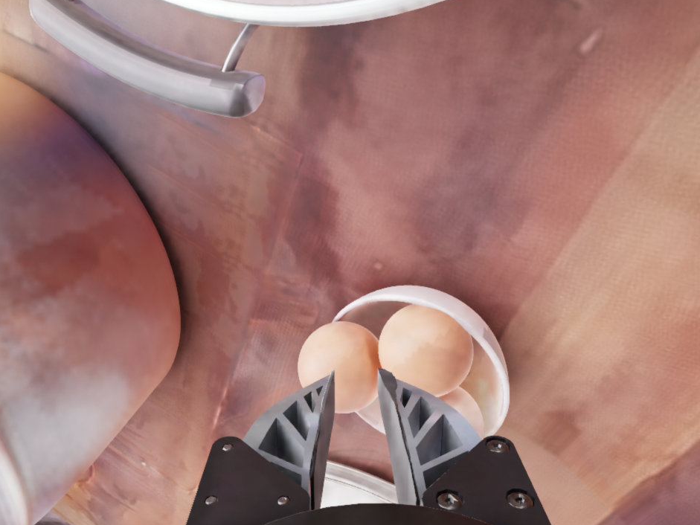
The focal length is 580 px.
The camera sees the spot at pixel (73, 1) at a depth of 0.230 metres.
From where the picture was taken, the spot at pixel (97, 414) is about 0.356 metres away.
From the camera's viewpoint, the farther of the spot at pixel (427, 314) and the spot at pixel (679, 45) is the spot at pixel (427, 314).
